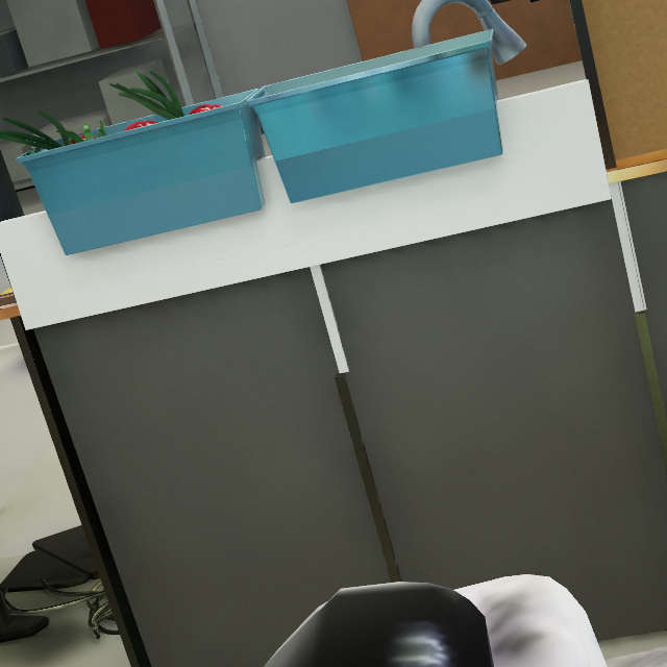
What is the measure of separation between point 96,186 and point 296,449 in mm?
386

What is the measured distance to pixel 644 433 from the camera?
63.15 inches

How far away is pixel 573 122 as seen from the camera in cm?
149.2

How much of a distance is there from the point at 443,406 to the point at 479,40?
1.350 ft

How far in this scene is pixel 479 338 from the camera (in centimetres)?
159.2

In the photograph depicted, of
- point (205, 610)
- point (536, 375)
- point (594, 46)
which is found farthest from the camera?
point (205, 610)

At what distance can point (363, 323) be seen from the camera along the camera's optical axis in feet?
5.264

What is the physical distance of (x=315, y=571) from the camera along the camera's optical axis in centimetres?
172.1

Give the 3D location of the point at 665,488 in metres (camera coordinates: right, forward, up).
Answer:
(0.378, 1.624, -0.176)

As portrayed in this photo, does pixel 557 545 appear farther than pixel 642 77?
Yes

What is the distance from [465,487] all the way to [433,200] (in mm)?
346

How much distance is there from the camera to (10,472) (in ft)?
9.296

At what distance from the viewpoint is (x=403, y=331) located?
1601mm

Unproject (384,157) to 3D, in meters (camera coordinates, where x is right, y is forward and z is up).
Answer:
(0.053, 1.496, 0.184)

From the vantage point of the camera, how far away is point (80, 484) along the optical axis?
1.722 m

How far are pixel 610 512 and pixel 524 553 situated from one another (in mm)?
113

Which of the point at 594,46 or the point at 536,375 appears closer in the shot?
the point at 594,46
